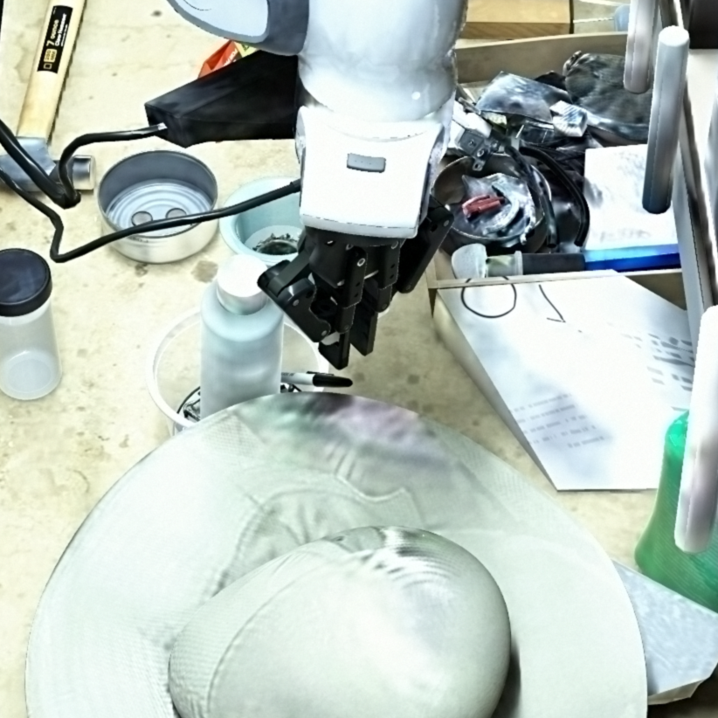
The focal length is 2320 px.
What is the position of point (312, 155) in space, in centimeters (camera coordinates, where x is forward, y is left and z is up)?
(124.3, 2.5, 10.9)

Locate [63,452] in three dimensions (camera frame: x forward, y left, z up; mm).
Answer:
(1552, 198, -62)

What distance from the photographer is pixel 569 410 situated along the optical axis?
1.551 m

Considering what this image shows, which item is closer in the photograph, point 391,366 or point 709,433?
point 709,433

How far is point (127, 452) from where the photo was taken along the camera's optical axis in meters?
1.551

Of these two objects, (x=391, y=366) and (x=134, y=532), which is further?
(x=391, y=366)

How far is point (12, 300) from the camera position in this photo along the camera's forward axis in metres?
1.501

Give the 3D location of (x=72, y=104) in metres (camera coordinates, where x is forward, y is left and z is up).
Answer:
(1.764, 0.218, 0.194)

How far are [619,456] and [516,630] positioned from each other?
0.215m

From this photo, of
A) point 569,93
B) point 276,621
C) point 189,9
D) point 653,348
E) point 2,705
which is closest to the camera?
point 189,9

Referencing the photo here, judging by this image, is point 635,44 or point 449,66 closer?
point 635,44

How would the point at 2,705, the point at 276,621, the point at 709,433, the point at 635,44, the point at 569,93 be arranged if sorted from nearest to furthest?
1. the point at 709,433
2. the point at 635,44
3. the point at 276,621
4. the point at 2,705
5. the point at 569,93

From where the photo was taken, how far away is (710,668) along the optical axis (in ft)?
4.548

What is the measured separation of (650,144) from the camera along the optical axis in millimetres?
922

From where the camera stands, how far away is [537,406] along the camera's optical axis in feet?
5.091

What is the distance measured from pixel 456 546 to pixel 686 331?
31.0 centimetres

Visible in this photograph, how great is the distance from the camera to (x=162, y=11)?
6.005 feet

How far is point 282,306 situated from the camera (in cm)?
133.4

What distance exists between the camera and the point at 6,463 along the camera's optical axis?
5.073 feet

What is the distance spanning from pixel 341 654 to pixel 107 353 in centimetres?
39.3

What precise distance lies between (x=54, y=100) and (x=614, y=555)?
566mm

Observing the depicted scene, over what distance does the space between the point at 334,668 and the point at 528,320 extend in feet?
1.226

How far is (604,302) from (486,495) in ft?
0.748
